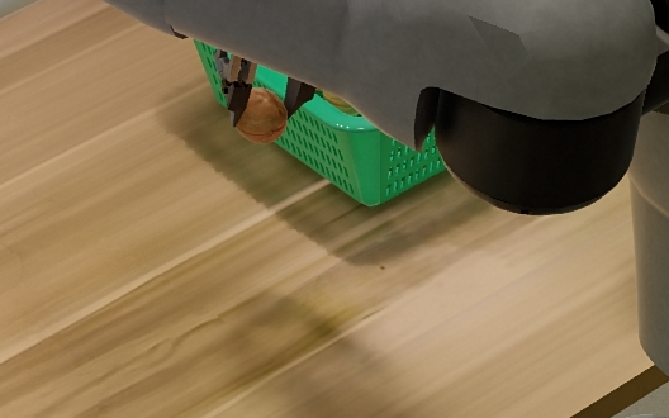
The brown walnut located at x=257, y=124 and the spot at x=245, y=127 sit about 0.01 m from each other.
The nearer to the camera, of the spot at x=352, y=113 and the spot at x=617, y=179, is the spot at x=617, y=179.
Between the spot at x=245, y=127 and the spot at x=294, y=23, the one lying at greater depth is the spot at x=245, y=127.
